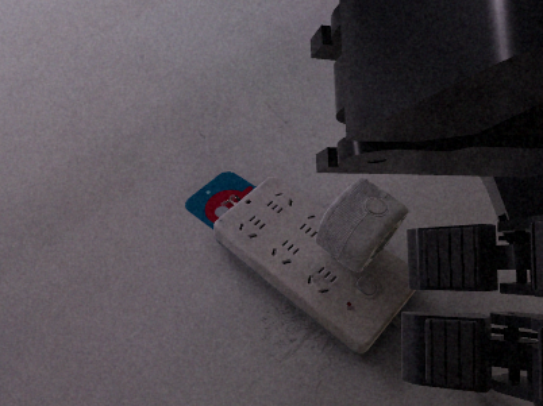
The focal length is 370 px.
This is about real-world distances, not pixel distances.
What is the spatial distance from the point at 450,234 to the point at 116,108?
519 millimetres

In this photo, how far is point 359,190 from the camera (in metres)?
0.286

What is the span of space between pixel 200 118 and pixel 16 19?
493mm

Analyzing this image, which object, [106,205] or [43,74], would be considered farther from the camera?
[43,74]

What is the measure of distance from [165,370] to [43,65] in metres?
0.566

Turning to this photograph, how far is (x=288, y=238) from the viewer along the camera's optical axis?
347mm

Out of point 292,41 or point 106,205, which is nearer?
point 106,205

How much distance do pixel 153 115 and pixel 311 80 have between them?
23.3cm

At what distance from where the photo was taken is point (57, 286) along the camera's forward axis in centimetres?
35.2

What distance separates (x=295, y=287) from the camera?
1.031ft

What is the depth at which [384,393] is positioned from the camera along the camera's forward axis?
0.287 metres

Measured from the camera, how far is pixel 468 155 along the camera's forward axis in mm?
65

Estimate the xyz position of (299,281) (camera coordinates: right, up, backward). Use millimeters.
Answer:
(22, -70, -318)

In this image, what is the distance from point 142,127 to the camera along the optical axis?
51.5cm

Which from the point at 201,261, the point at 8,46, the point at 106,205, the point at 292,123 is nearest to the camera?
the point at 201,261

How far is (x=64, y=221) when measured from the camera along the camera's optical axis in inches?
16.07

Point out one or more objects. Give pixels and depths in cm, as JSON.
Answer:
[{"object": "white mosquito repellent heater", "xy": [374, 224], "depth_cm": 26.8}]

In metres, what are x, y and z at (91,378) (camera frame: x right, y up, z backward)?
(-0.156, -0.152, -0.292)
